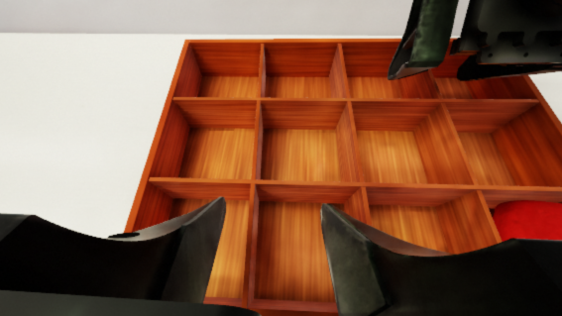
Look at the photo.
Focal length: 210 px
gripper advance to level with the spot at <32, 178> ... 2.1 in
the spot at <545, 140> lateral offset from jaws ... right 9.2 in
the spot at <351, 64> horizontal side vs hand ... right
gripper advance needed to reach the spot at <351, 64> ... 7.5 in
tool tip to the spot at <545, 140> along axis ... 2.9 in
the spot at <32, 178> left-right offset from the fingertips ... left 10.1 in
